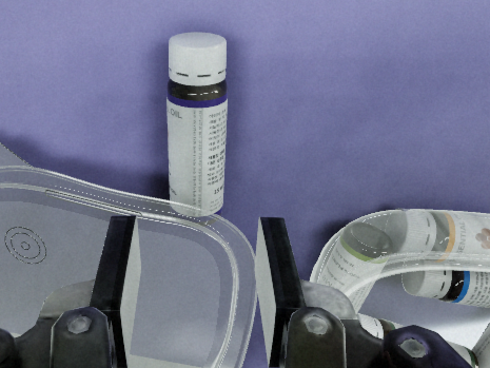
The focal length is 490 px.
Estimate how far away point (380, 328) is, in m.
0.259
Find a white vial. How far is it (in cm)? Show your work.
Position in the image: (198, 174)
Opposite edges: (168, 147), (225, 147)
Size in pixels = 225 - 168 = 57 px
Physical size ≈ 2.3 cm
Depth = focal length · physical size / size in pixels = 490 · 2.3 / 57 = 19.8 cm
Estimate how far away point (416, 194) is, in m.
0.232
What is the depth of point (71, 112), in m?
0.209
